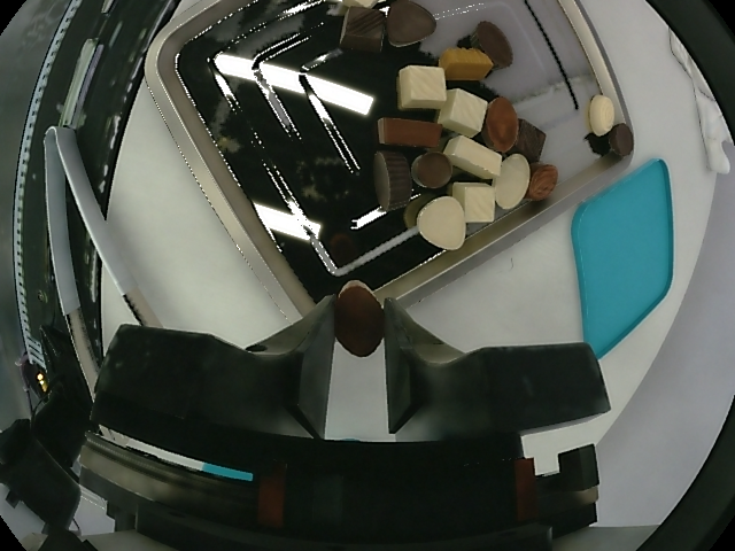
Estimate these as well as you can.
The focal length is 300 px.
Okay, the dark brown chocolate at pixel column 439, row 164 versus the blue box lid at pixel column 635, row 238: which one's closer to the camera?

the dark brown chocolate

Distance of the spot at column 217, row 243 from the lens? No need to be exact.

18 centimetres

Depth of the dark oval chocolate at pixel column 489, row 38 from the viewer? No need to be exact.

15 centimetres

How far away does the spot at column 422, row 83 sit from the point where this was shot? No need to be exact.

15 centimetres

Where along the depth axis is the spot at column 85, row 129, counting from the camera? No need to be exact.

14 centimetres

does the spot at column 90, row 94 exceed 8 centimetres in distance from the camera
True or false?

true

how far away is the spot at column 91, row 72 from the camera in this shot
No need to be exact.

12 centimetres

